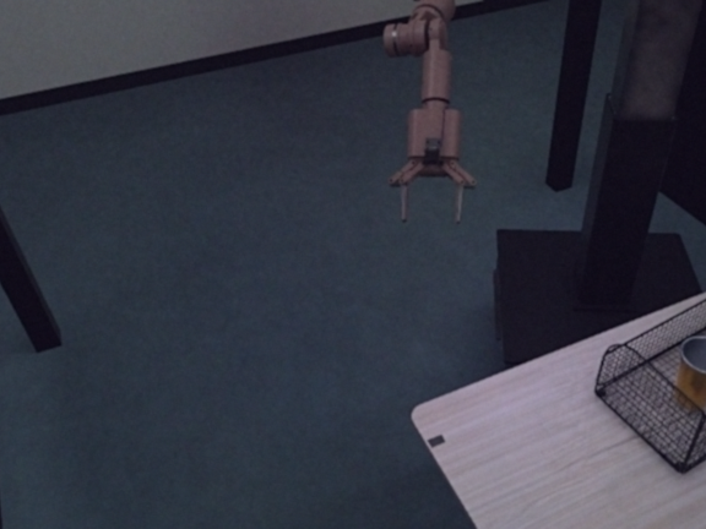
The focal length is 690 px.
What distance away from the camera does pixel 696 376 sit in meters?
1.119

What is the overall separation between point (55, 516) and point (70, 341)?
675mm

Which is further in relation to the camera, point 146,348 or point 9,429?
point 146,348

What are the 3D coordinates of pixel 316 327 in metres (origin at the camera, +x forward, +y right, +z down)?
(2.344, -0.122, 0.215)

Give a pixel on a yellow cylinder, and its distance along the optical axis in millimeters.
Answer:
(705,363), 1182 millimeters

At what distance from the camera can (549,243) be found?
2.105 metres

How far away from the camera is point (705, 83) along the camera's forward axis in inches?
95.46

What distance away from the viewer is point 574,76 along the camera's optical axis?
2.531 metres

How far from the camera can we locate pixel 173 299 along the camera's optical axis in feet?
8.222

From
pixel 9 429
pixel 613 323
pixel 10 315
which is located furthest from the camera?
pixel 10 315

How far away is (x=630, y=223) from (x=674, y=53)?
17.21 inches

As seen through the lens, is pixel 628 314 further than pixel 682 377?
Yes

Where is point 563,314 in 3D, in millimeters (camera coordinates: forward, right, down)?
(1864, 578, 137)

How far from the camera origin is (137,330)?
7.863 ft

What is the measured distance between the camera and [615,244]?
5.670 ft

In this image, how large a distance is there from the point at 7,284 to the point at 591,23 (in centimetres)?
213.4

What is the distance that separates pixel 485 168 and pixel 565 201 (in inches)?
15.97

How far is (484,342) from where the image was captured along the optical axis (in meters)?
2.236
